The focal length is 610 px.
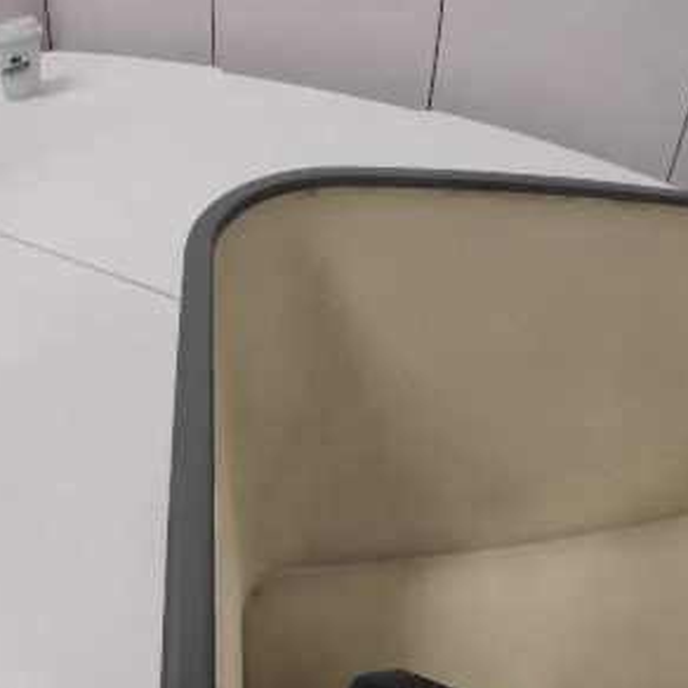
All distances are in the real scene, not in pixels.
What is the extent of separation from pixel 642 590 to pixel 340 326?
0.253 m

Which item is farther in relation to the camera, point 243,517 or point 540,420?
point 540,420

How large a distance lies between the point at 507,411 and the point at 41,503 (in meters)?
0.252

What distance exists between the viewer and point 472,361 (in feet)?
0.764

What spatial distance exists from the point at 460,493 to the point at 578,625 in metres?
0.109

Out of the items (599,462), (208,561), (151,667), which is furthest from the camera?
(599,462)

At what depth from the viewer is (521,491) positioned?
292 millimetres

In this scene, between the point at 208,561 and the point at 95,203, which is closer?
the point at 208,561

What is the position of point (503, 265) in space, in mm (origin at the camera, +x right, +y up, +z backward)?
(57, 27, -209)

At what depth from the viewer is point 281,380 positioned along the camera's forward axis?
0.706 ft

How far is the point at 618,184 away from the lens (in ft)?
0.654

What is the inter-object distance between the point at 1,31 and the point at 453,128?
2.266 ft

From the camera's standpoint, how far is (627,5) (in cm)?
74.5

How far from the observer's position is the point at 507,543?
32.0 centimetres

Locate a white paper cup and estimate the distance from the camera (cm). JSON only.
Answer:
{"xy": [20, 74], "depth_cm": 77.1}

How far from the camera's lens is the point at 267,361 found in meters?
0.205

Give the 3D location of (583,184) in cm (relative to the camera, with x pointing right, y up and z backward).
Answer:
(8.4, 5.3, -19.4)

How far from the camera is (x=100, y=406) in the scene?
0.366m
